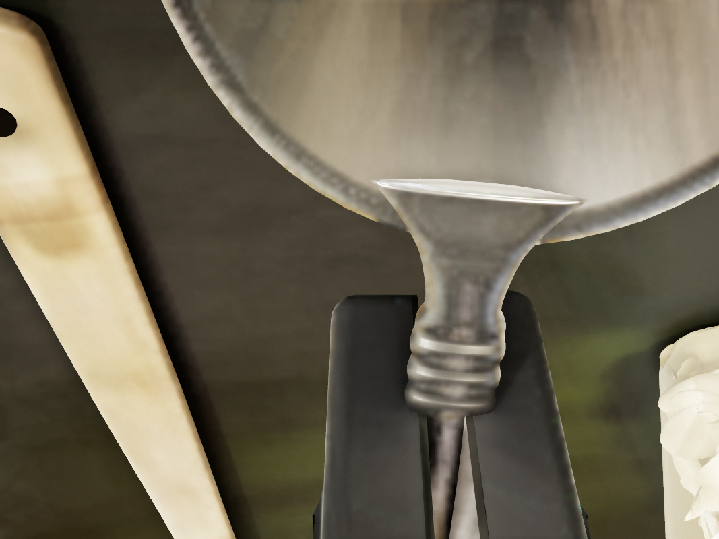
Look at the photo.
Comparing the wooden spoon at <17, 113> with the spot at <517, 476>, the nearer to the camera is the spot at <517, 476>.
The camera sees the spot at <575, 446> at a depth of 25 centimetres.
Between the spot at <46, 34> and the spot at <612, 408>, the one closer to the camera is the spot at <46, 34>.
In this image, the depth of the spot at <522, 46> is roughly 5 centimetres.
From where the picture was taken, the spot at <668, 250> is about 20 centimetres away.
Along the camera's viewing axis, the spot at <232, 160> is 18 centimetres out.
